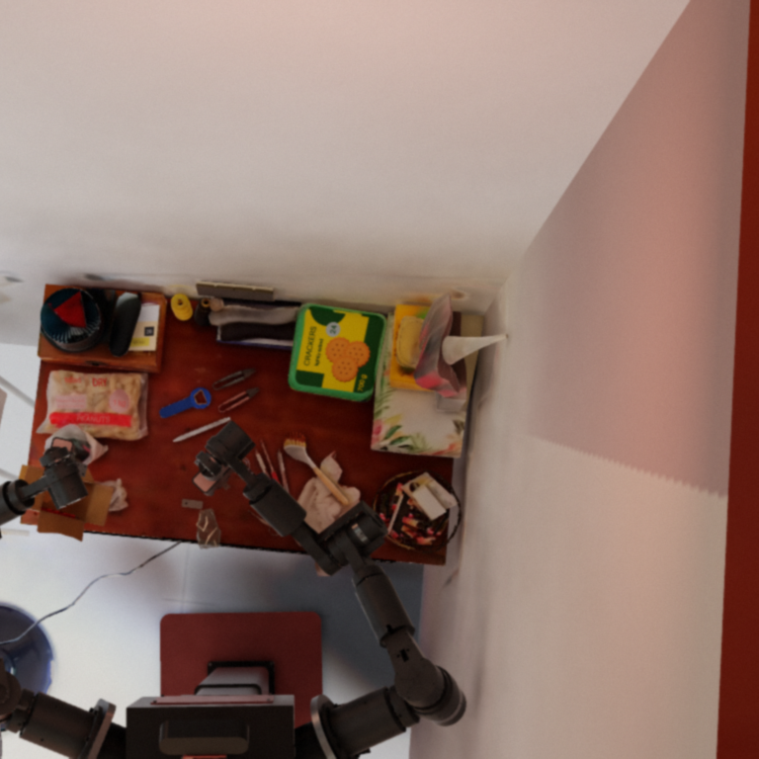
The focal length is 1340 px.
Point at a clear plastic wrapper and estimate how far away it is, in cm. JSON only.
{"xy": [212, 536], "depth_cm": 302.0}
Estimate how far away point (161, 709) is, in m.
2.492
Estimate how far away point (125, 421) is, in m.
3.021
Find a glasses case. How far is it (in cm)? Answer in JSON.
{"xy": [120, 346], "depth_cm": 297.4}
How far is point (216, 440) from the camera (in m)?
2.609
